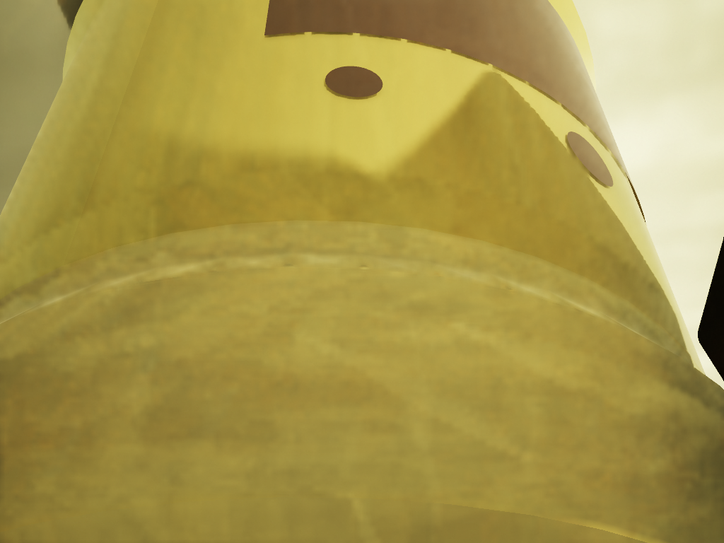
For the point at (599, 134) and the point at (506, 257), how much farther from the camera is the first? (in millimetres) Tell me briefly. Around 34 mm, I think.
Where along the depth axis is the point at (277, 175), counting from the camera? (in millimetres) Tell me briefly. 74 mm or so.
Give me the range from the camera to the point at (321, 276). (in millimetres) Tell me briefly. 60 mm from the camera.
